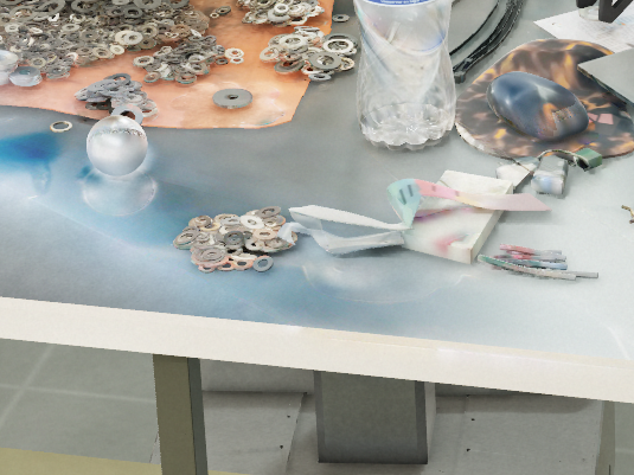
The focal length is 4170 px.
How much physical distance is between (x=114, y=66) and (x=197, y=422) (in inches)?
18.67

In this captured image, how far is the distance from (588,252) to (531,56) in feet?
1.06

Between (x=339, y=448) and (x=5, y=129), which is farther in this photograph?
(x=339, y=448)

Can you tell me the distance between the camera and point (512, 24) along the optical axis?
3697 millimetres

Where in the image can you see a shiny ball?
(122, 143)

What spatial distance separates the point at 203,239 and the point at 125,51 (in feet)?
1.25

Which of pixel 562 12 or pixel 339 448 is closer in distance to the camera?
pixel 562 12

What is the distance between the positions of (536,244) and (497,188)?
0.08m

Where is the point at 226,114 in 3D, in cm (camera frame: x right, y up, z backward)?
(-7.7, 10.6, -357.7)

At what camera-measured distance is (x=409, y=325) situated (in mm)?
3238

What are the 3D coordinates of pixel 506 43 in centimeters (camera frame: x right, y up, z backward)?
(16.7, 17.1, -367.6)

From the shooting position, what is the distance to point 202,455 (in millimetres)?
3332

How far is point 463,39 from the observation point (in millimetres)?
3687

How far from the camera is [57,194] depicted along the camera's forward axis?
3463 millimetres

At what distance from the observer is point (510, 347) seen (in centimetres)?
319.9

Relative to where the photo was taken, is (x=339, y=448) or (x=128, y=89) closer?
(x=128, y=89)

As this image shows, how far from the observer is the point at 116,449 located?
5164mm

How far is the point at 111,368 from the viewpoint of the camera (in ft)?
17.53
